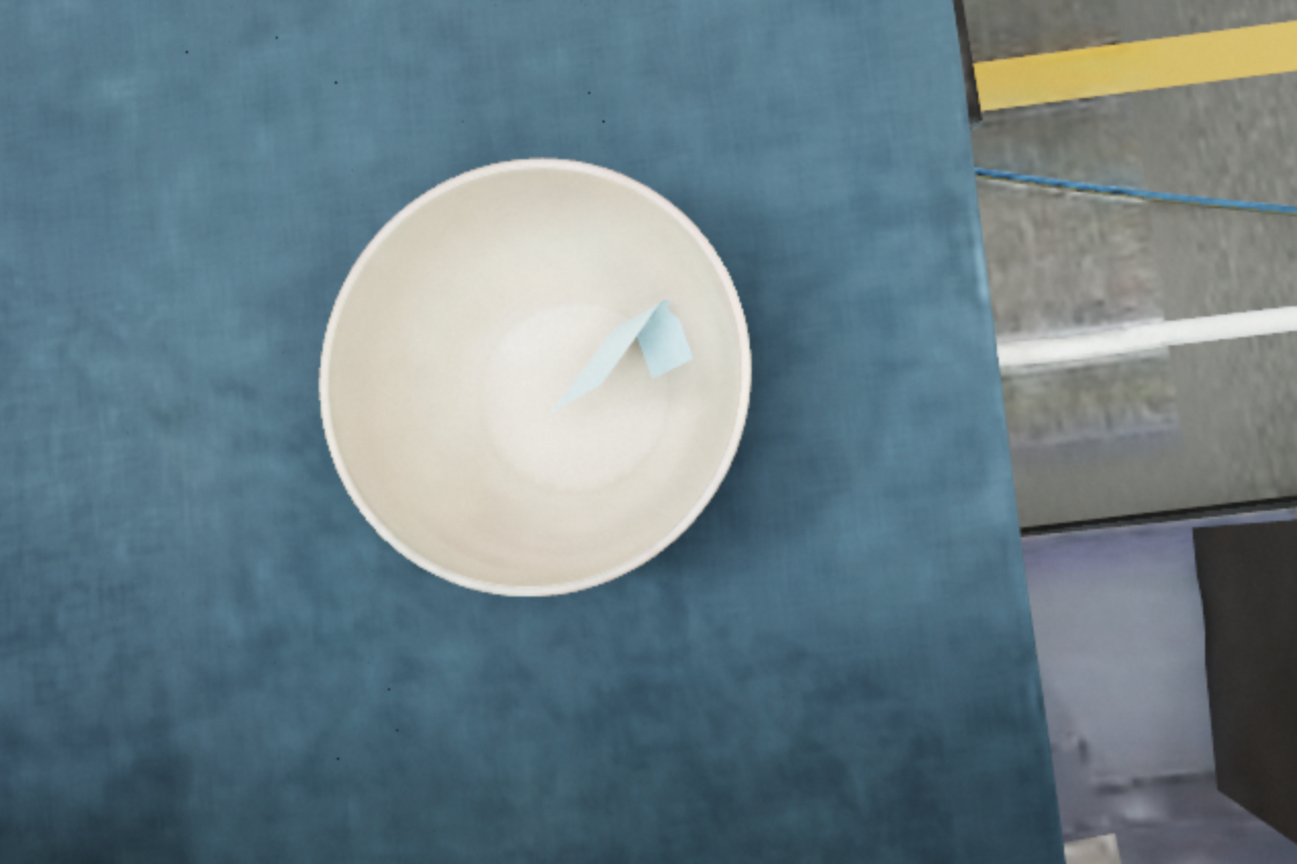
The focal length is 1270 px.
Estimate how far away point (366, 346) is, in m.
0.359
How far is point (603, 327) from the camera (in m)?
0.387
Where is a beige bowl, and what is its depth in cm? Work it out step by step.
Position in the image: (591, 246)
Endpoints: (536, 159), (536, 596)
Size in pixels = 596 - 159 = 437 px
Physical size ≈ 11.8 cm
Depth = focal length × physical size / size in pixels = 1270 × 11.8 / 437 = 34.3 cm
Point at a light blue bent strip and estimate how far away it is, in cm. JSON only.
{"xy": [662, 342], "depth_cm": 38.1}
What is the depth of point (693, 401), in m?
0.376
